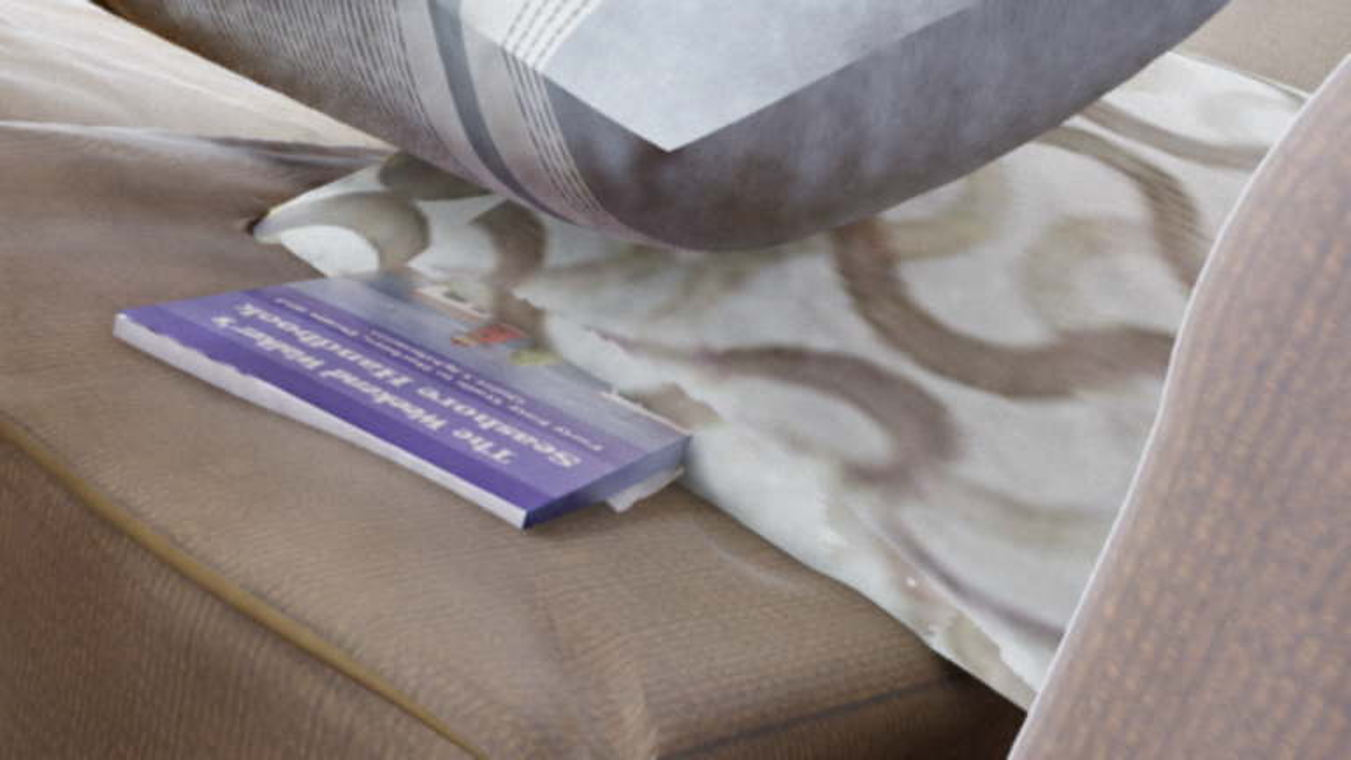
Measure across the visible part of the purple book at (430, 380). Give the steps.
Actual span ≈ 16.3 cm
Endpoints: (239, 291), (660, 488)
Span in the image = √((660 - 239)² + (488 - 291)²) = 465 px
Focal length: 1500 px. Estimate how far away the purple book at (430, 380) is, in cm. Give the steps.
Depth = focal length · actual span / span in the image = 1500 · 16.3 / 465 = 52.6 cm
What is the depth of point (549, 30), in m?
0.414
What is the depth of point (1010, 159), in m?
0.600
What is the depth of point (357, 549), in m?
0.377
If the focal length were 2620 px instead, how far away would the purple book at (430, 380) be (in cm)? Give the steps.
Depth = focal length · actual span / span in the image = 2620 · 16.3 / 465 = 91.8 cm
